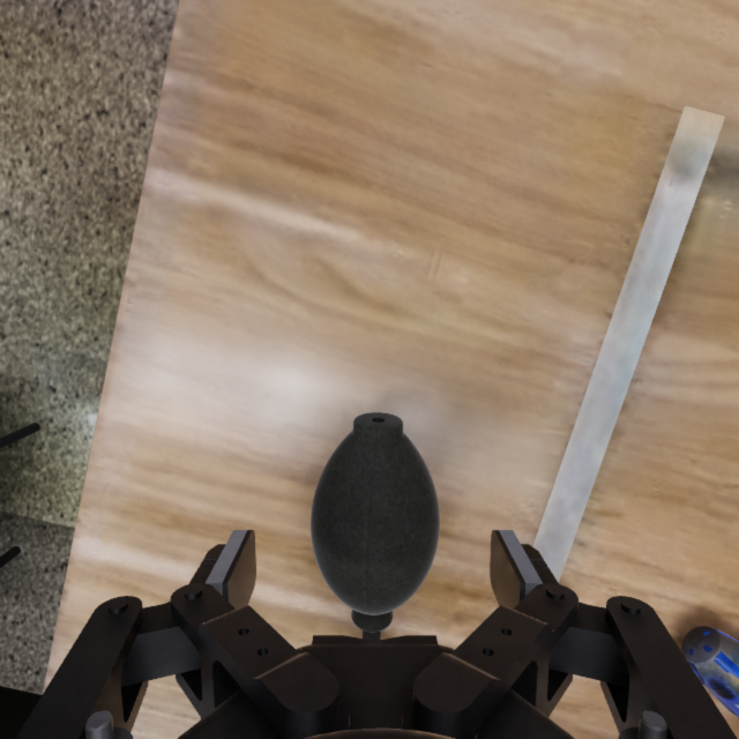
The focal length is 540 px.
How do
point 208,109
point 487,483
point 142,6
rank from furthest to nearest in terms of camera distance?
point 142,6, point 487,483, point 208,109

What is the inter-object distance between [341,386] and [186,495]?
3.54 inches

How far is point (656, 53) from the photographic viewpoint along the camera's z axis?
0.221 meters

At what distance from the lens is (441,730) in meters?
0.100

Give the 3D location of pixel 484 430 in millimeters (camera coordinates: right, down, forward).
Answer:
(53, 28, 248)

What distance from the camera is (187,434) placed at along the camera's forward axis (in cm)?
24.7

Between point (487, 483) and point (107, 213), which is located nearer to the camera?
point (487, 483)

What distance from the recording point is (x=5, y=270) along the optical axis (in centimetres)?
108.7

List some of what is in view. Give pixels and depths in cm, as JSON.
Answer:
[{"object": "black air blower", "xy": [377, 491], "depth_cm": 19.9}]

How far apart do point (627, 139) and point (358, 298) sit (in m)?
0.132

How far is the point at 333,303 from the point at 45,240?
1.076 m

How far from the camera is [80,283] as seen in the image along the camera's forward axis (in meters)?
1.092

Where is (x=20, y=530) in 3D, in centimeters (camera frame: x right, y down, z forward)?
(-76.7, 35.4, 118.2)

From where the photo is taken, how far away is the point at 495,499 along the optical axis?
254 millimetres

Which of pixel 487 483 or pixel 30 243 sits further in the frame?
pixel 30 243

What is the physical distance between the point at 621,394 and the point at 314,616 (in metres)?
0.180

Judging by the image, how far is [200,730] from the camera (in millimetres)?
106

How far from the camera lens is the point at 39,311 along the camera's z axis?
43.35 inches
